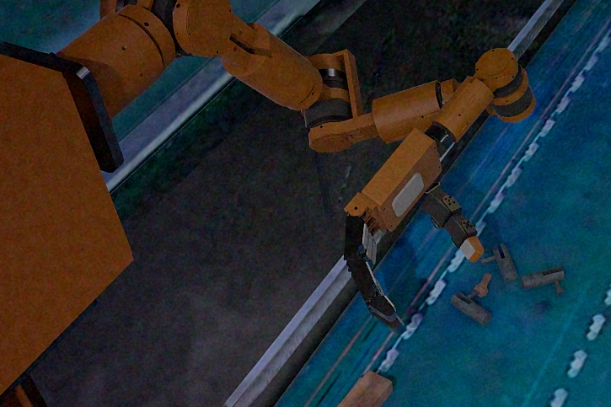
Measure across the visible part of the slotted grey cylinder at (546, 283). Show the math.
True size ≈ 6.5 cm
Opposite edges: (524, 289), (563, 279)
Apparent size = √((563 - 524)² + (289 - 279)²) = 40 px
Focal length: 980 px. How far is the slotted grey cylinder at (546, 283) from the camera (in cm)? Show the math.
Depth = focal length · true size / apparent size = 980 · 6.5 / 40 = 159.2 cm
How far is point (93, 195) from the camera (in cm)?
117.7
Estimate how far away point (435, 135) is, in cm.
141.4
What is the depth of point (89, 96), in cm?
112.8
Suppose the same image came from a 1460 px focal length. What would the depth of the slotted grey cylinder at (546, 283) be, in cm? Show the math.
Depth = focal length · true size / apparent size = 1460 · 6.5 / 40 = 237.2 cm
